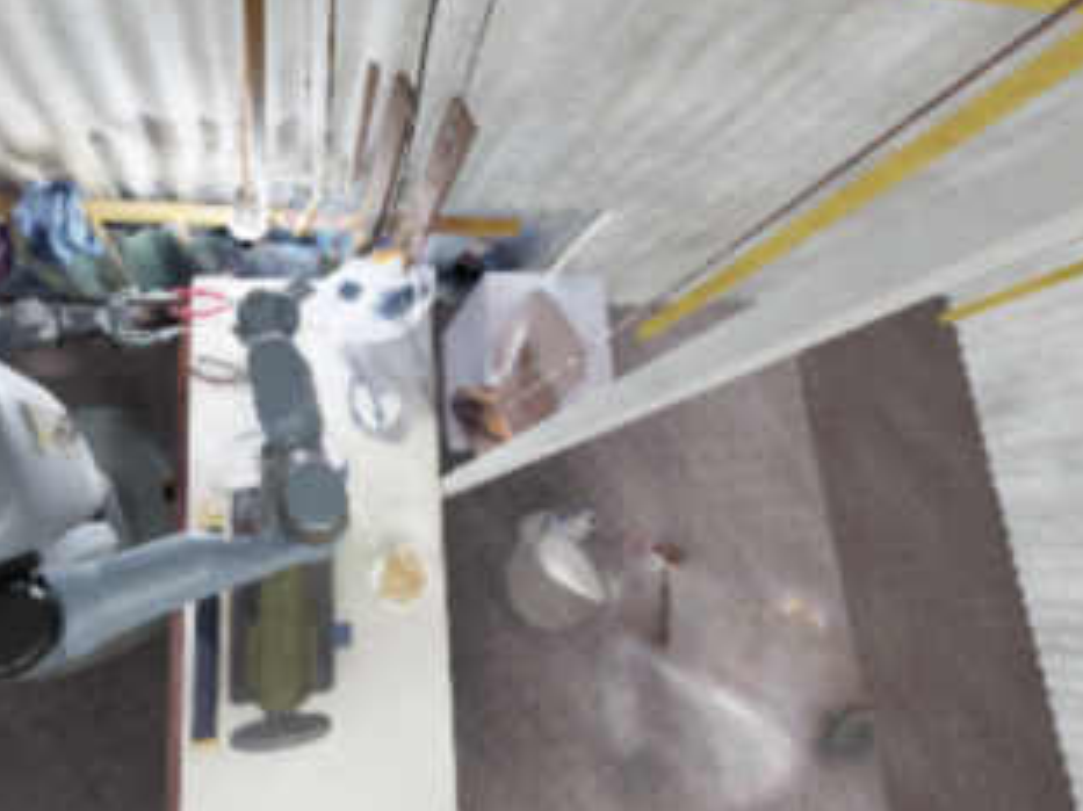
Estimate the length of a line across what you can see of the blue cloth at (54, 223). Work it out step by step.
Physical size ≈ 14.8 cm
Edge pixels: (46, 188), (64, 267)
Size in the image = sqrt((64 - 46)^2 + (267 - 188)^2) = 81 px
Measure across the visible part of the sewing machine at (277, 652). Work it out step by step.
Physical size ≈ 17.7 cm
Edge pixels: (230, 652), (334, 652)
Size in the image = 334 - 230 = 104 px
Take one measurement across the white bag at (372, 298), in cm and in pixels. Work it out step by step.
Physical size ≈ 15.0 cm
Edge pixels: (370, 261), (376, 340)
Size in the image = sqrt((376 - 370)^2 + (340 - 261)^2) = 79 px
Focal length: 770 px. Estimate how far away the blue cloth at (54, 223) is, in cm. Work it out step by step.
Depth = focal length * physical size / size in the image = 770 * 14.8 / 81 = 140.7 cm
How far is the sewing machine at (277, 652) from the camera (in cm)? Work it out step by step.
Depth = focal length * physical size / size in the image = 770 * 17.7 / 104 = 131.0 cm
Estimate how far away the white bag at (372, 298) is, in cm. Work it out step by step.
Depth = focal length * physical size / size in the image = 770 * 15.0 / 79 = 146.2 cm
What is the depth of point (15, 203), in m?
1.290
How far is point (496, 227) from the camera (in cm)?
156.9
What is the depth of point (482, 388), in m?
1.669
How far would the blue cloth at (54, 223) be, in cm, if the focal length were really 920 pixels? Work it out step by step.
Depth = focal length * physical size / size in the image = 920 * 14.8 / 81 = 168.1 cm
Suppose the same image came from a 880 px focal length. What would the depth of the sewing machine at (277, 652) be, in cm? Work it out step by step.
Depth = focal length * physical size / size in the image = 880 * 17.7 / 104 = 149.8 cm
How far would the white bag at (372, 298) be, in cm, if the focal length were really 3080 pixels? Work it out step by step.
Depth = focal length * physical size / size in the image = 3080 * 15.0 / 79 = 584.8 cm
